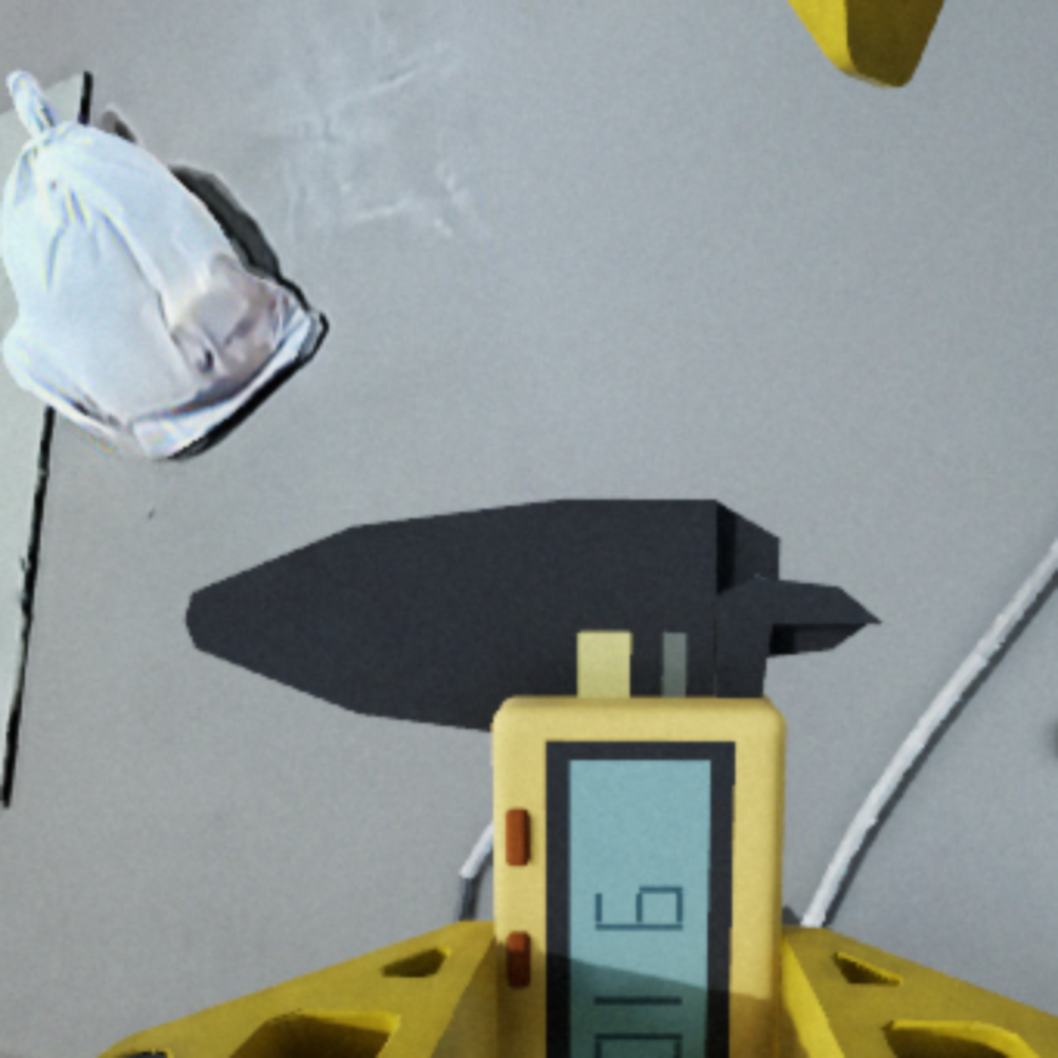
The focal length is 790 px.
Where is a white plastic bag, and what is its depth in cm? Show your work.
Position in the image: (147, 249)
Edge pixels: (6, 362), (183, 186)
Apparent span = √((183 − 6)² + (362 − 186)²) = 250 px
Physical span ≈ 10.1 cm
Distance from the camera = focal length × physical span ÷ apparent span = 790 × 10.1 ÷ 250 = 31.9 cm
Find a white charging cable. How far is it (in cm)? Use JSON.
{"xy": [954, 696], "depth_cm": 18.1}
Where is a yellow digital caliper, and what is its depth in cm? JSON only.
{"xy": [643, 885], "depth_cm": 8.0}
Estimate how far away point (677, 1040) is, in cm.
8.2
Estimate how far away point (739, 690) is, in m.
0.09
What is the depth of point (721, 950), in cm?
8.1
